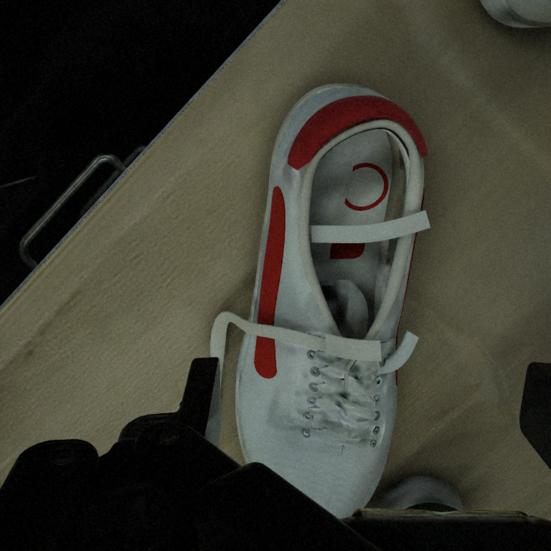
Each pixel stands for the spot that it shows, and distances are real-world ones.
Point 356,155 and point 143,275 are 0.130 m apart.
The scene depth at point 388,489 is 0.338 m.
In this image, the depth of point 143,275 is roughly 0.301 m.
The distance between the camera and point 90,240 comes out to 0.295 m.
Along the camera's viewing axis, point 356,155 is 0.268 m out.
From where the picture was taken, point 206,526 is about 0.088 m away.
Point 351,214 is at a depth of 0.276 m.
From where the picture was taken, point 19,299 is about 0.303 m away.
